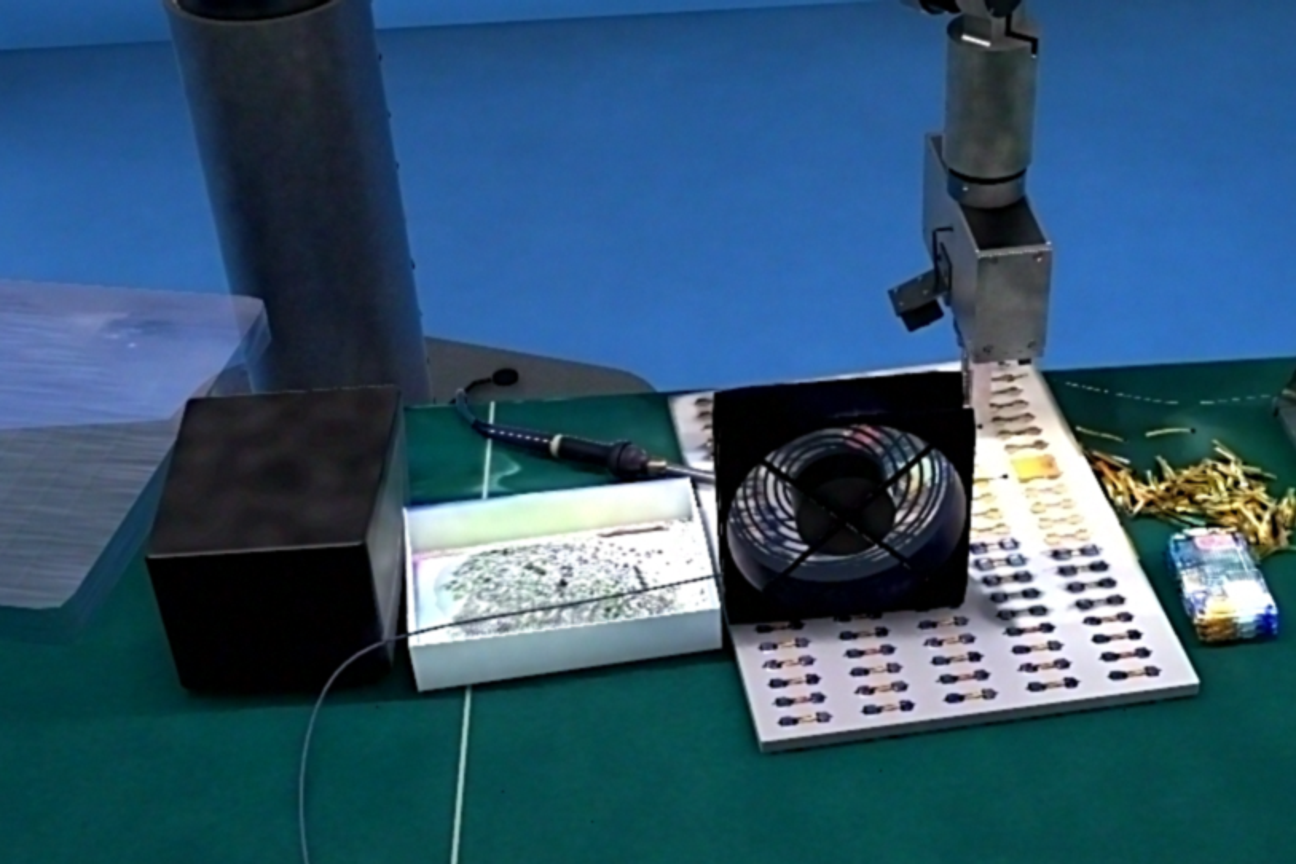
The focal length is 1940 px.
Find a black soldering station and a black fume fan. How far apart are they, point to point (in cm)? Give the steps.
Black soldering station: at (290, 480), depth ≈ 108.1 cm
Black fume fan: at (888, 455), depth ≈ 107.2 cm
Gap in the image plane ≈ 33.2 cm
Depth gap = 108.1 − 107.2 = 0.9 cm
Total distance = √(gap in the image plane² + depth gap²) = √(33.2² + 0.9²) = 33.2 cm
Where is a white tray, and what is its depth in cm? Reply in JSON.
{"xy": [665, 526], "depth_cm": 118.8}
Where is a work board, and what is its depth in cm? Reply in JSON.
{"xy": [1057, 485], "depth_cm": 119.5}
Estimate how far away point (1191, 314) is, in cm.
275.4
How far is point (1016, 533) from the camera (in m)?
1.160
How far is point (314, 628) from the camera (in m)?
1.071
